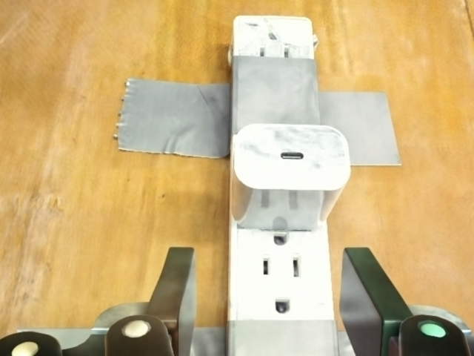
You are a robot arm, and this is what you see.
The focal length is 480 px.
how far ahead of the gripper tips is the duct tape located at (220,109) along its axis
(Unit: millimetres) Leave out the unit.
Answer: 134
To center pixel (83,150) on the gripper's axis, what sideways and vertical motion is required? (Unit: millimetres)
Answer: left by 90; up by 11
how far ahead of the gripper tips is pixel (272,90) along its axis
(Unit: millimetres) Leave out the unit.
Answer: 112
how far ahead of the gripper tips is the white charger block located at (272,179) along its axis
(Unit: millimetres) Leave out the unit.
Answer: 35
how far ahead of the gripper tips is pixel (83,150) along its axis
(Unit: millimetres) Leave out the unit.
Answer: 119
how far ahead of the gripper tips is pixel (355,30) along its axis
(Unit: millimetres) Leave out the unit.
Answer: 182
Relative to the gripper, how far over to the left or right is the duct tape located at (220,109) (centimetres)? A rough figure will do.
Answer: left by 2
